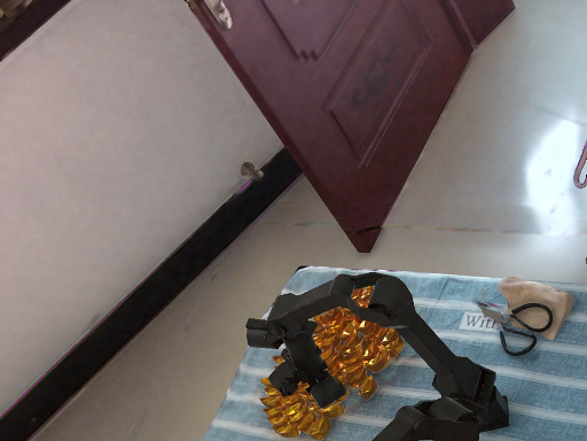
what depth is the surface at (300,1) at
A) 3.15 m B) 4.58 m
A)
From where this photo was taken, how far away is the black handled scissors seen at (498,315)?
A) 4.50 m B) 1.27 m C) 2.39 m D) 8.47 m
C)
The glossy amber curved shell seen at (357,383) is how far from the camera?
A) 8.75 m B) 2.44 m C) 4.62 m
B)
What's the camera-distance offset of the surface at (393,182) beyond the tan irregular block seen at (531,289)?
A) 0.78 m B) 1.19 m C) 1.81 m D) 2.77 m
B)
Find the distance between the surface at (533,340) and the camera.
A) 1.11 m B) 2.28 m
B)
The surface at (362,428) and the surface at (432,32): which is further from the camera?
A) the surface at (432,32) B) the surface at (362,428)
A)
please estimate depth for the surface at (289,408)
A) 4.51 m B) 2.48 m
B)
